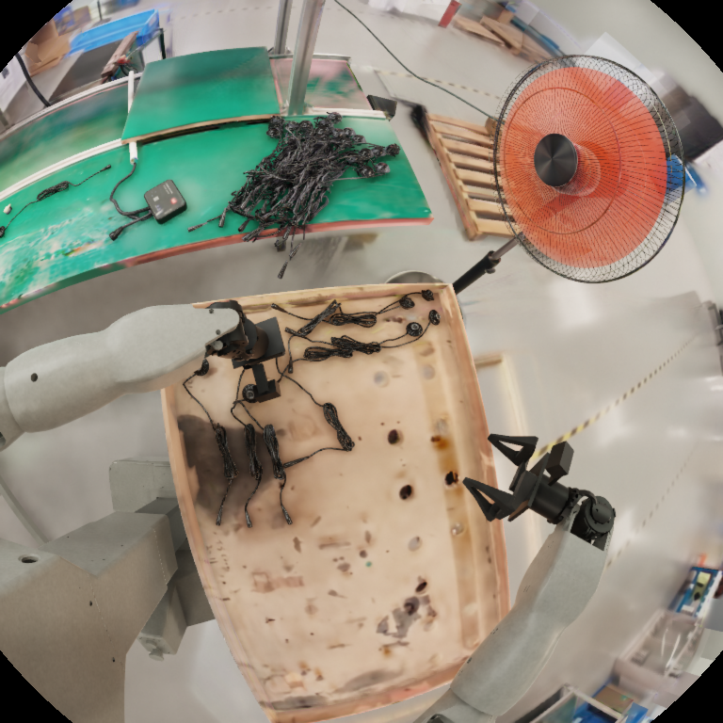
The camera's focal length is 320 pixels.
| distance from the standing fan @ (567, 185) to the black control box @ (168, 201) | 31.6 in |
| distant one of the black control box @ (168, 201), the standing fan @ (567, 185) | the black control box |
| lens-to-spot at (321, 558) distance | 23.6 in |
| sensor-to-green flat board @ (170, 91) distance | 22.5 in |
